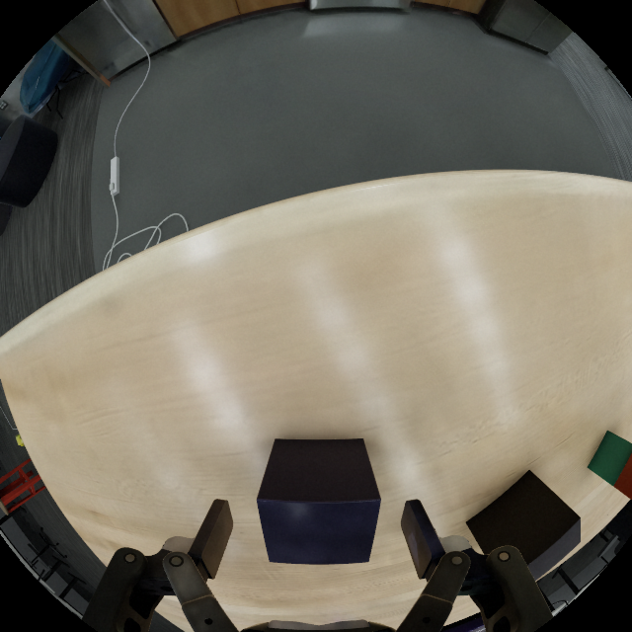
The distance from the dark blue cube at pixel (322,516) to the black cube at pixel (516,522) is 15.5 centimetres.
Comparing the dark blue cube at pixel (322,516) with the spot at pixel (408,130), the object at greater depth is the spot at pixel (408,130).
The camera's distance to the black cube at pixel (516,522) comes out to 10.6 centimetres.
